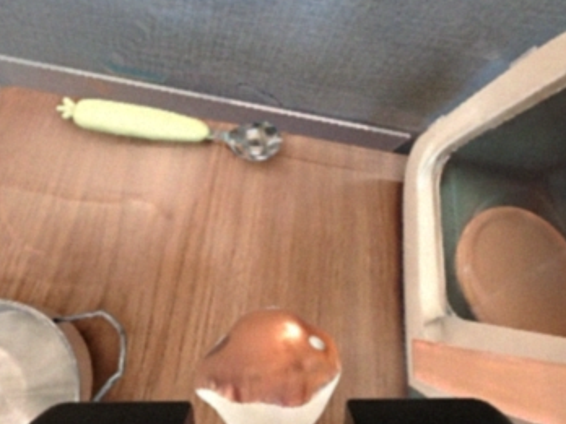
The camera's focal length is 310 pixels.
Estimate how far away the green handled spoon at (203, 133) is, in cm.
20.2
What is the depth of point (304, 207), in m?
0.222
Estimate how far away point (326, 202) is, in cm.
22.5
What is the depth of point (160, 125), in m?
0.208
